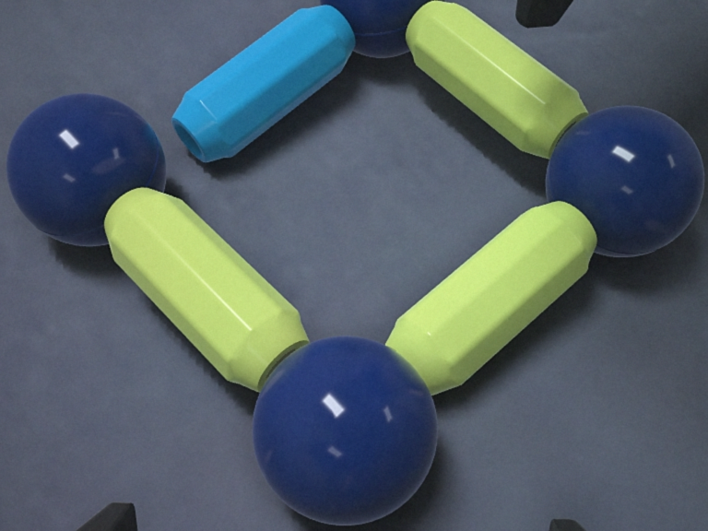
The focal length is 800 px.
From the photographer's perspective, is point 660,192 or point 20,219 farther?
point 20,219

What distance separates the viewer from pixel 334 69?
20.8 centimetres

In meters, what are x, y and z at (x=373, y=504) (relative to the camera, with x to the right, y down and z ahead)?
(0.003, 0.041, 0.138)

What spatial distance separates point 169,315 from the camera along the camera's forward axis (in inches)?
6.41

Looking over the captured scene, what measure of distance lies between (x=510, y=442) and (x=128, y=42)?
15.4 centimetres

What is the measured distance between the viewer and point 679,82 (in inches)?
8.96

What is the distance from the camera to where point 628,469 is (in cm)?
16.5

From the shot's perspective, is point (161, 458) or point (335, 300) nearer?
point (161, 458)

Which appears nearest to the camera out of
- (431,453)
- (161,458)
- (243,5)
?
(431,453)

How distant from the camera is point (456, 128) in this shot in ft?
0.709

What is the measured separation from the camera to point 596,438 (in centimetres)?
16.8

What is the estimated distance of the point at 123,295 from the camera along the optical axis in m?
0.185

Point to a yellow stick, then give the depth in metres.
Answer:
(192, 275), 0.157 metres

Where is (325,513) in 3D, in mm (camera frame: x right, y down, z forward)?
(-5, 43, 138)

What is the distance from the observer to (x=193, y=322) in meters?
0.155

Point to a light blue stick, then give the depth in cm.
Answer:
[281, 56], 20.0 cm

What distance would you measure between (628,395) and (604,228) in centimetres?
3.7

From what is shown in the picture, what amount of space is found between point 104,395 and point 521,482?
89mm

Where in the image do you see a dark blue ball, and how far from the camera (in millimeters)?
(371,455), 134 millimeters

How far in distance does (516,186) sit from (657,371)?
0.058m
